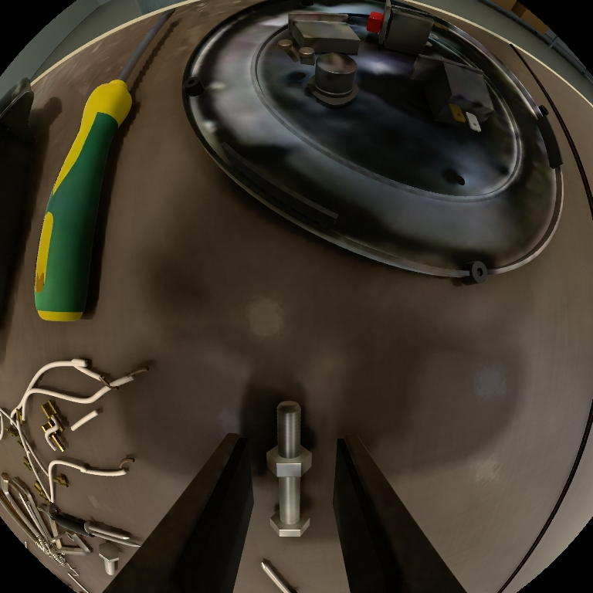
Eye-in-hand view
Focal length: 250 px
Operator: What depth does the camera see the silver bolt seen at <289, 449> at? (Unit: cm)
Robot: 6.8 cm
Operator: camera to the grey flanged cylinder seen at <333, 77> distance pls
(Unit: cm)
Robot: 6.6 cm
Operator: Say whether point <166, 370> is located less than 10 cm from the camera that shot this.
Robot: yes
Operator: Estimate depth: the grey switch block seen at <456, 93>. (Unit: cm)
Robot: 6.1 cm
